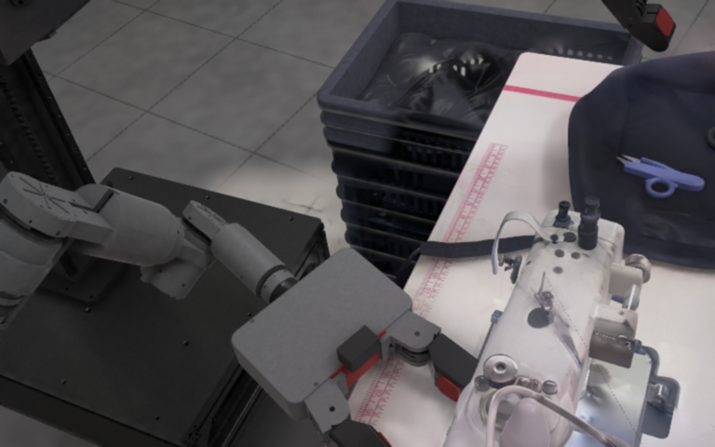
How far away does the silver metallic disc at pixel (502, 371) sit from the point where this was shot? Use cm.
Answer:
60 cm.
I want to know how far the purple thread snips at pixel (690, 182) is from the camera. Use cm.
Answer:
103 cm.
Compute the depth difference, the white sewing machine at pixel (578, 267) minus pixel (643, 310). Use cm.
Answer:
-22 cm.
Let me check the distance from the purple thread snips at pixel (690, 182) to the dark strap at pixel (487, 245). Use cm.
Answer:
28 cm.
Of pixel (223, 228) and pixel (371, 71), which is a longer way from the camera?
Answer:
Pixel (371, 71).
